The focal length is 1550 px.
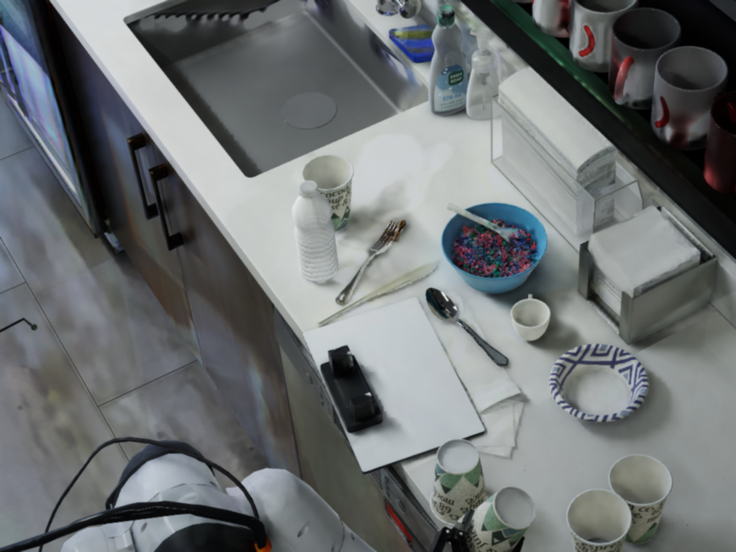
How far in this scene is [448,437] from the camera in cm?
235.8

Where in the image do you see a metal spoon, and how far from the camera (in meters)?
[434, 297], 2.540 meters

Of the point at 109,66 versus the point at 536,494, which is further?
the point at 109,66

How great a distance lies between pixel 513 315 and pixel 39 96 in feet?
5.447

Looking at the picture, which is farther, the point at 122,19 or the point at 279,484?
the point at 122,19

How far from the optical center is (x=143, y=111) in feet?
9.621

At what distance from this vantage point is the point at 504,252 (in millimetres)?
2577

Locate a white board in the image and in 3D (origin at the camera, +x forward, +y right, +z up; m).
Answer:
[400, 334], at (2.506, 0.053, -0.095)

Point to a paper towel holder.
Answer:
(555, 187)

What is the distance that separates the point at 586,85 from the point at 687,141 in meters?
0.165

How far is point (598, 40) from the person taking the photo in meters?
1.889

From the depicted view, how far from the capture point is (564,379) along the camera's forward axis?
7.905ft

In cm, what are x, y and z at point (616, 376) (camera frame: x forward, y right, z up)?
(242.4, 38.9, -15.8)

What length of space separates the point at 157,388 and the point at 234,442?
0.250m

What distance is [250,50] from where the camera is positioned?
3298 millimetres

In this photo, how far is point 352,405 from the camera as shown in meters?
2.356

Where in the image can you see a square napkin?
[637, 250]

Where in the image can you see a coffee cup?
[607,516]

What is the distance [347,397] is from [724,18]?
0.828 meters

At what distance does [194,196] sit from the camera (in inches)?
112.69

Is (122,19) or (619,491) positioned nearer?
(619,491)

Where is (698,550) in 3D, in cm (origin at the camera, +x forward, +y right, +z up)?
(220.4, 47.0, -39.1)
